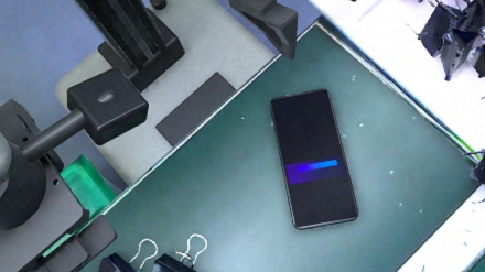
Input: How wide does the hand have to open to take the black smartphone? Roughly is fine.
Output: My estimate is 0.07 meters.
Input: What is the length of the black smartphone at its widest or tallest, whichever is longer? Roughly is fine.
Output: Probably 0.15 meters.
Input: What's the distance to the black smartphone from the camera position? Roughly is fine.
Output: Roughly 0.54 meters from the viewpoint.
